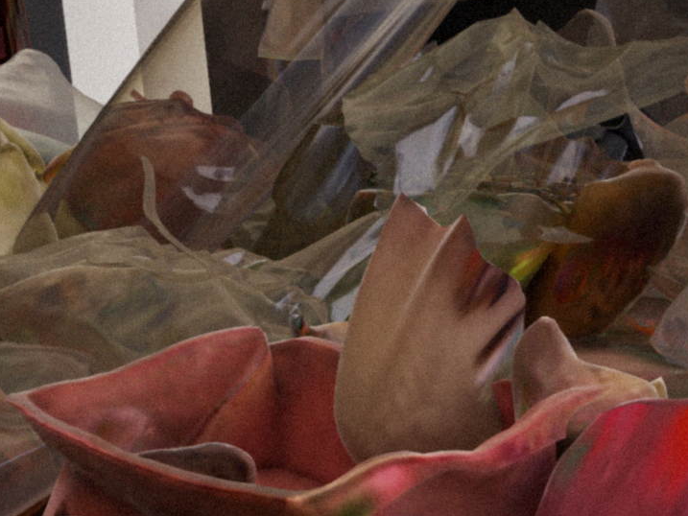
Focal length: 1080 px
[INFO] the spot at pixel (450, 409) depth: 57.9 cm
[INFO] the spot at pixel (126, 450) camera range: 65.3 cm
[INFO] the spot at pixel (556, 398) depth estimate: 51.0 cm
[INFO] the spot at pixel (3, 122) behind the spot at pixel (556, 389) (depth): 94.4 cm
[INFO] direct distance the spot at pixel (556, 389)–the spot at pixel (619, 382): 3.5 cm
